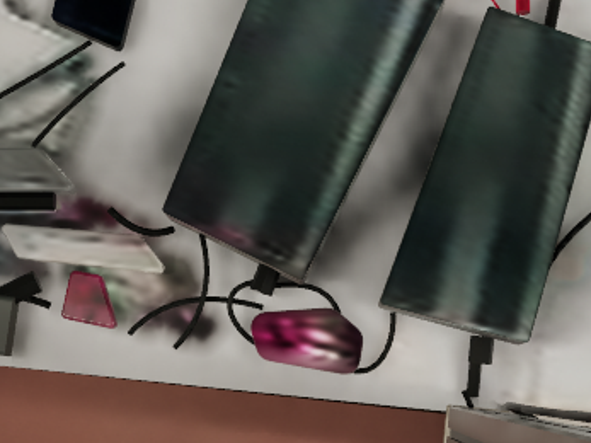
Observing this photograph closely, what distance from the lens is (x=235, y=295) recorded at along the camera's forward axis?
1.197 m

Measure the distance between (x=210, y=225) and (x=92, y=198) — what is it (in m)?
0.116

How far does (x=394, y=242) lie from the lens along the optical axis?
1.200m

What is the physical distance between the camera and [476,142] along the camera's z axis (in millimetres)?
1149

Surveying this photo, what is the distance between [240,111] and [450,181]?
0.164 m

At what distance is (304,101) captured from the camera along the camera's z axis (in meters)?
1.155

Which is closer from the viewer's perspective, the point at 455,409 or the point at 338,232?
the point at 455,409

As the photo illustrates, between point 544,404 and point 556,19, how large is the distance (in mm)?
296

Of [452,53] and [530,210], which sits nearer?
[530,210]

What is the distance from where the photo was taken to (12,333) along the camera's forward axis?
118.9 cm

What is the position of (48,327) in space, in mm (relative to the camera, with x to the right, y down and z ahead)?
(-191, 82, 1197)

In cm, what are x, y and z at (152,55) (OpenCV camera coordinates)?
(-11.3, -13.1, 122.1)

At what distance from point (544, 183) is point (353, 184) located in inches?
5.75

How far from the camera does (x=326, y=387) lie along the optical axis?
46.74 inches

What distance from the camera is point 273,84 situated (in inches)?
45.55

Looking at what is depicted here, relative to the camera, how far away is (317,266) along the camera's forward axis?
1.198 meters

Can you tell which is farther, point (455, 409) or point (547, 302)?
point (547, 302)
